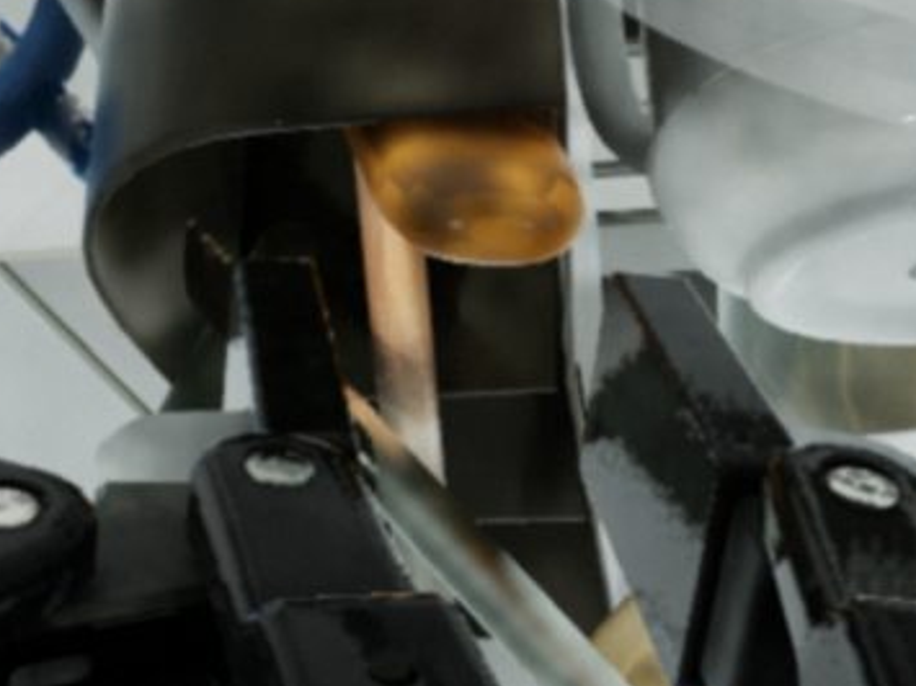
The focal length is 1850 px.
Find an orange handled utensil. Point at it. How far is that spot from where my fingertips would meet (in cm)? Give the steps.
Where the fingertips would meet: at (444, 362), depth ≈ 17.2 cm
Orange handled utensil: at (527, 184), depth ≈ 16.5 cm
Ahead = object depth − fingertip depth = 16.5 − 17.2 = -0.7 cm
Right of the fingertips ≈ 0.7 cm
Down from the fingertips ≈ -1.6 cm
Distance = √(ahead² + right² + down²) = √((-0.7)² + 0.7² + (-1.6)²) = 1.9 cm
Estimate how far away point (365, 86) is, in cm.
17.7
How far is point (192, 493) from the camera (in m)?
0.124
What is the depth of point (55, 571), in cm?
11.4
